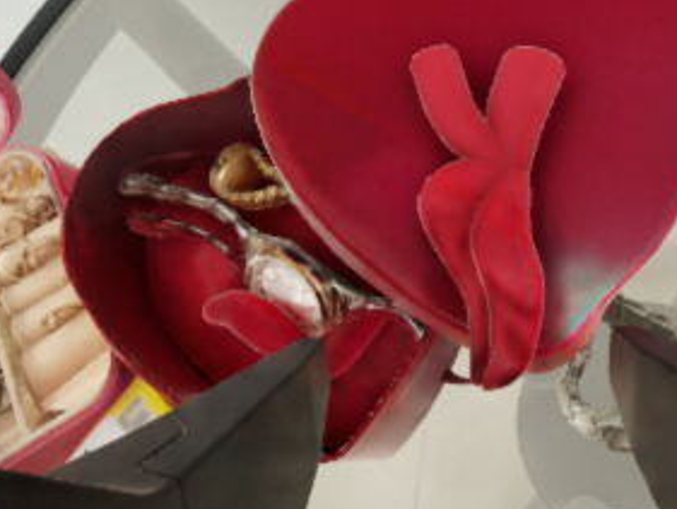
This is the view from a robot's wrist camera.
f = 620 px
Compared to the red heart-shaped lid @ (x=526, y=170), how much farther from the lens is the spot at pixel (x=507, y=15)?
1.0 in

Which one is less deep in the scene, the watch @ (x=266, y=259) or the spot at pixel (x=555, y=145)?
the spot at pixel (x=555, y=145)

How much is the distance from the watch @ (x=266, y=259) to the red heart-shaped lid @ (x=526, y=170)?
3.4 in

